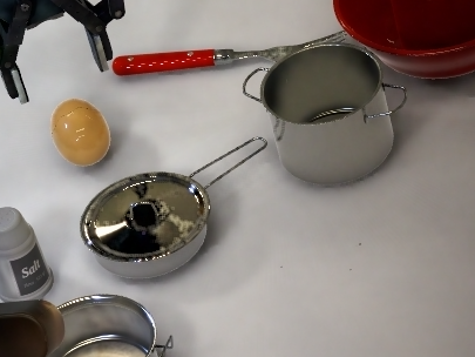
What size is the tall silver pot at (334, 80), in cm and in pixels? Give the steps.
Actual span ≈ 11.2 cm
Edge pixels: (301, 48), (369, 172)
Span in the image = sqrt((369 - 301)^2 + (172 - 48)^2) = 141 px
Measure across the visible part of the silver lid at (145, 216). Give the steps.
Actual span ≈ 9.8 cm
Edge pixels: (84, 232), (209, 201)
Span in the image = sqrt((209 - 84)^2 + (232 - 201)^2) = 129 px
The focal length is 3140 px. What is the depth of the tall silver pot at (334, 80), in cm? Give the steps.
Distance from the camera = focal length * actual span / span in the image = 3140 * 11.2 / 141 = 249.4 cm
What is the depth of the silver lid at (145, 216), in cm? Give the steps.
Distance from the camera = focal length * actual span / span in the image = 3140 * 9.8 / 129 = 238.5 cm
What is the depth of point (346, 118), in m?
2.36
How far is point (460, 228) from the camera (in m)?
2.34
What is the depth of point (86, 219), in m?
2.40
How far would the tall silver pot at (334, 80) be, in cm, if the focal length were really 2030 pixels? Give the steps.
Distance from the camera = focal length * actual span / span in the image = 2030 * 11.2 / 141 = 161.2 cm
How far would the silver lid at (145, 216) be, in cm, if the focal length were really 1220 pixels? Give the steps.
Distance from the camera = focal length * actual span / span in the image = 1220 * 9.8 / 129 = 92.7 cm
